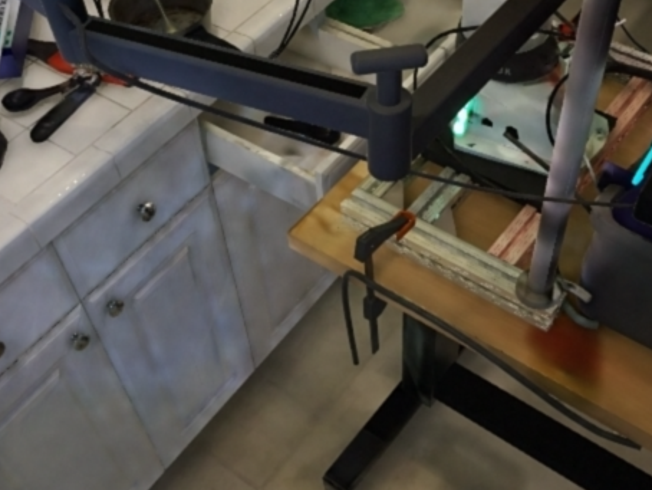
Query: I need to know if the cabinet door at (181,331) is closer than 110 cm to the camera. Answer yes or no.
Result: no
Query: How far does the black utensil at (59,109) lie from the point of view of this shot? I need it in cm.
Result: 121.1
Query: Work out how far the point at (122,131) is from the camera's viewpoint. I need it in cm.
Result: 119.1
